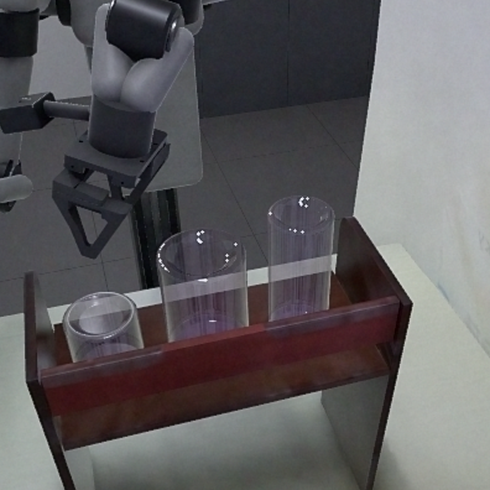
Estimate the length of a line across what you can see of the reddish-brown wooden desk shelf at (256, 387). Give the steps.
Physical size ≈ 39.6 cm
Edges: (41, 424), (399, 364)
Size in the image = √((399 - 41)² + (424 - 364)²) = 363 px
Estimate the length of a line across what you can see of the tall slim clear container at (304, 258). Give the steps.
Physical size ≈ 7.0 cm
Edges: (267, 258), (331, 258)
Size in the image = 331 - 267 = 64 px
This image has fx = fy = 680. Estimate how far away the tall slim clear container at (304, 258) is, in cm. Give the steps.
Distance from the camera = focal length · physical size / size in the image = 680 · 7.0 / 64 = 74.4 cm
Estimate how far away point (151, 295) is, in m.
1.301
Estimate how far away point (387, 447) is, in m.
1.035
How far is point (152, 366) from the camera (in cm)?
66.8
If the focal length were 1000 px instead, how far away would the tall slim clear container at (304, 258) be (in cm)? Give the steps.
Distance from the camera = focal length · physical size / size in the image = 1000 · 7.0 / 64 = 109.4 cm
